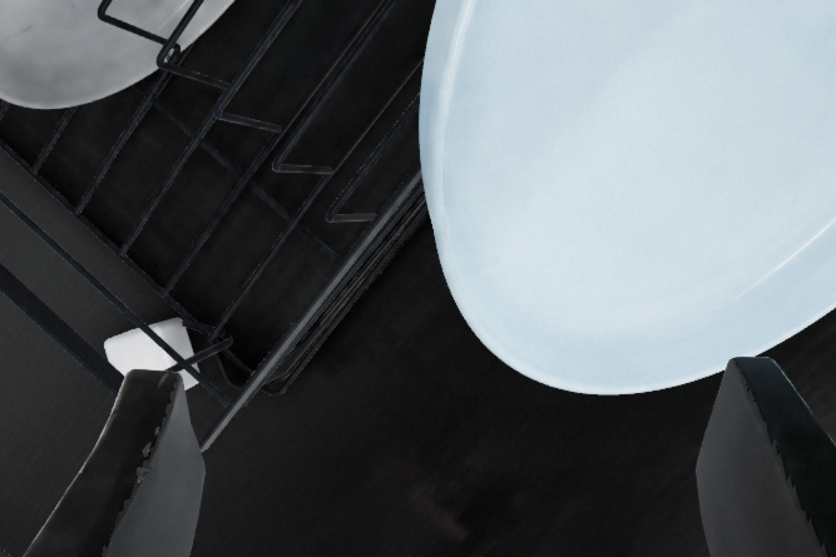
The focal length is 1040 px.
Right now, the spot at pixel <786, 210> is 0.176 metres from the gripper tips.
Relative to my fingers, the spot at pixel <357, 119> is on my left.
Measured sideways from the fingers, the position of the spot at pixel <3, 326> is 0.195 metres left.
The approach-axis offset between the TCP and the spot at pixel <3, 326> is 0.299 metres.
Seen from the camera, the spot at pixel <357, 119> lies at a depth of 0.456 metres.
